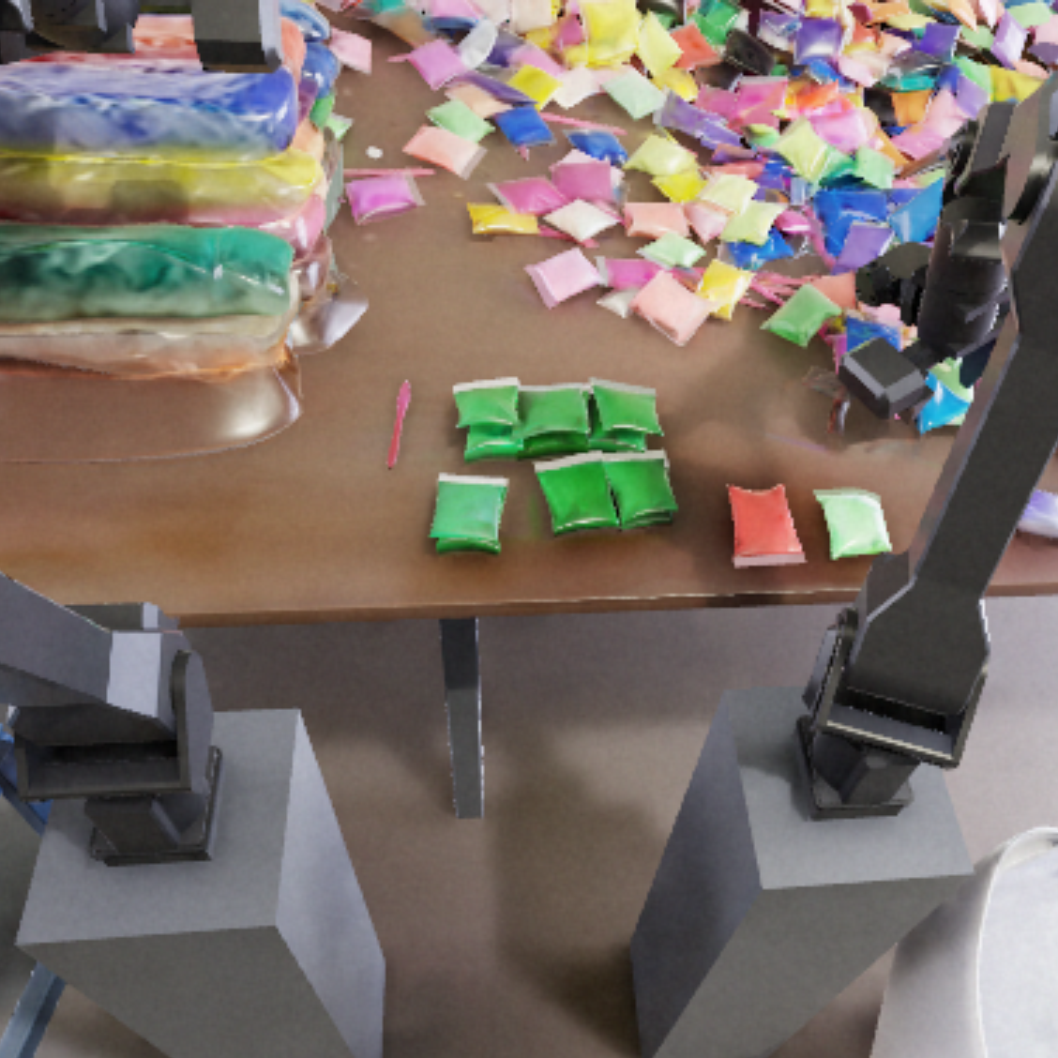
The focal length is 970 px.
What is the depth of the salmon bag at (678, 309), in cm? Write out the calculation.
True size ≈ 6.6 cm
Edges: (647, 284), (699, 326)
Size in the image = √((699 - 647)² + (326 - 284)²) = 67 px
Distance from the camera = focal length × true size / size in the image = 970 × 6.6 / 67 = 95.6 cm
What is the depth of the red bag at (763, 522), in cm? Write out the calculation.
True size ≈ 4.8 cm
Edges: (734, 526), (792, 520)
Size in the image = √((792 - 734)² + (526 - 520)²) = 58 px
Distance from the camera = focal length × true size / size in the image = 970 × 4.8 / 58 = 80.3 cm
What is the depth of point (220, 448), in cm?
76.9
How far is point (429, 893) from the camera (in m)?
1.197
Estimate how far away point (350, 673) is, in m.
1.376
